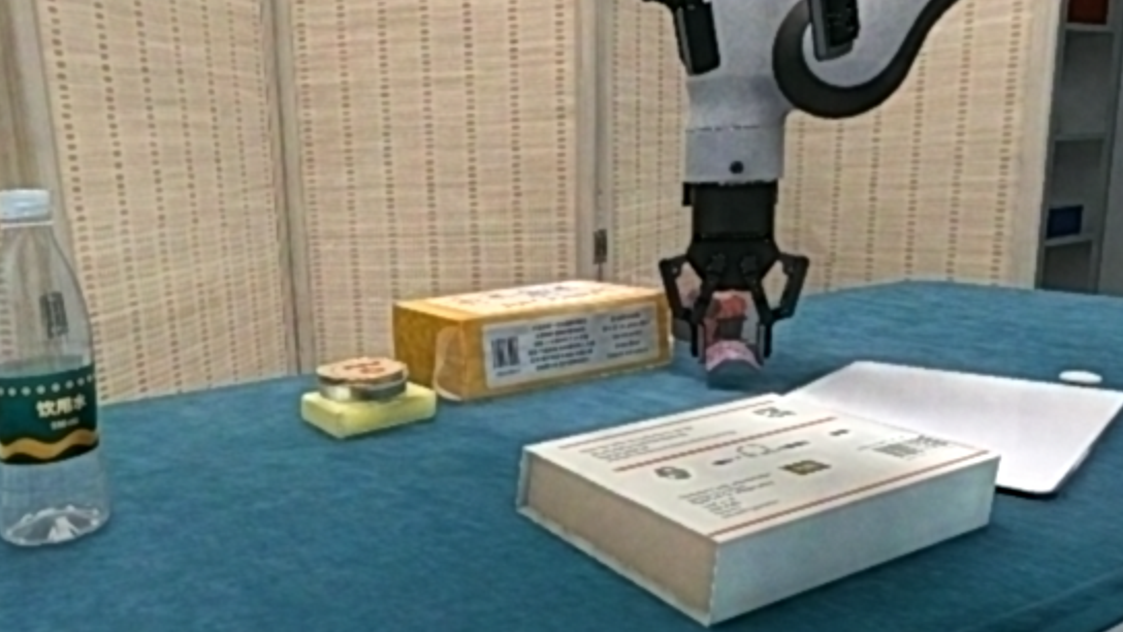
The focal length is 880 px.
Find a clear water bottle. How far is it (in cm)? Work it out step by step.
Location: (15, 343)
Opposite edges: (26, 219), (56, 542)
Apparent size = sqrt((56 - 26)^2 + (542 - 219)^2) = 324 px
Real size ≈ 18.8 cm
Distance = focal length * real size / apparent size = 880 * 18.8 / 324 = 51.1 cm
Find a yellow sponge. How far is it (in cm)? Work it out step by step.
Location: (401, 412)
Opposite edges: (303, 417), (435, 403)
Apparent size = sqrt((435 - 303)^2 + (417 - 403)^2) = 133 px
Real size ≈ 11.3 cm
Distance = focal length * real size / apparent size = 880 * 11.3 / 133 = 74.8 cm
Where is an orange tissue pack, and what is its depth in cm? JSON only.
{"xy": [607, 314], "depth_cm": 86.6}
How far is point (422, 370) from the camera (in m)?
0.864
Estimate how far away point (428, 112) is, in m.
1.359
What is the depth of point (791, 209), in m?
1.638
